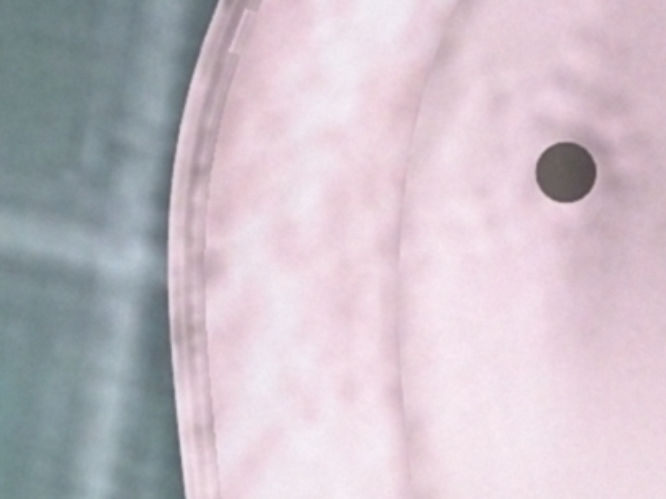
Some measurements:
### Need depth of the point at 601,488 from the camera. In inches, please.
5.4 in or so.

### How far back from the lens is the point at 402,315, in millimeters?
I'd say 139 mm.

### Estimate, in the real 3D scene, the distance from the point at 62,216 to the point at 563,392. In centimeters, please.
Around 5.5 cm, point to point.

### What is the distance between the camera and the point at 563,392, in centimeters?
Depth: 13.6 cm.

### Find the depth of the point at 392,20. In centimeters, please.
Approximately 12.8 cm.

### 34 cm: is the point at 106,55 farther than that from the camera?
no

